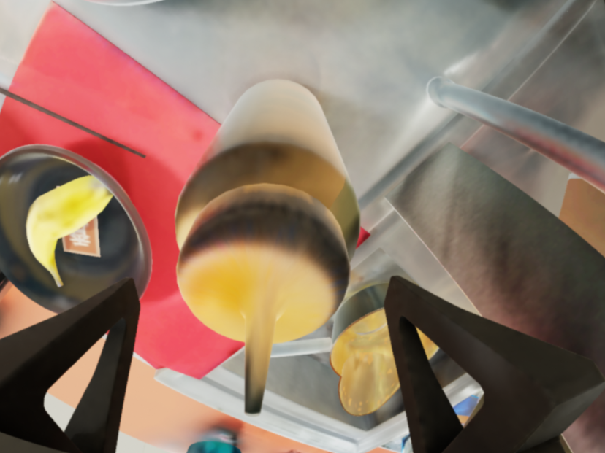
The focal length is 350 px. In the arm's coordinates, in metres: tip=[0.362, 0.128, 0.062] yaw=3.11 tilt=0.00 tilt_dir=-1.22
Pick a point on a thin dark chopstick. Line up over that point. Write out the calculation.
Thin dark chopstick: at (50, 113)
Spot straight below the gripper: (262, 264)
Offset right in the image ≈ -0.206 m
Offset up in the image ≈ 0.029 m
Image right, in the arm's axes = (cos(yaw), sin(yaw)) = (cos(3.11), sin(3.11)) = (-1.000, 0.032)
Image up, in the arm's axes = (-sin(yaw), cos(yaw)) = (-0.032, -1.000)
Move = offset right · image right + offset up · image up = -0.206 · (-1.000, 0.032) + 0.029 · (-0.032, -1.000) = (0.205, -0.036) m
New position = tip + move = (0.362, 0.128) + (0.205, -0.036) = (0.567, 0.092) m
Length of the move = √(0.205² + (-0.036)²) = 0.208 m
Lined up to begin with (within 0.02 m)? 0.208 ≥ 0.02, so no
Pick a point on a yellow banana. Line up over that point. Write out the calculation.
Yellow banana: at (63, 217)
Spot straight below the gripper: (262, 264)
Offset right in the image ≈ -0.190 m
Offset up in the image ≈ -0.066 m, ignoring height (the point only appears above the landing spot because of the viewpoint)
Image right, in the arm's axes = (cos(yaw), sin(yaw)) = (cos(3.11), sin(3.11)) = (-1.000, 0.032)
Image up, in the arm's axes = (-sin(yaw), cos(yaw)) = (-0.032, -1.000)
Move = offset right · image right + offset up · image up = -0.190 · (-1.000, 0.032) + (-0.066) · (-0.032, -1.000) = (0.192, 0.060) m
New position = tip + move = (0.362, 0.128) + (0.192, 0.060) = (0.554, 0.188) m
Length of the move = √(0.192² + 0.060²) = 0.201 m
Lined up to begin with (within 0.02 m)? 0.201 ≥ 0.02, so no
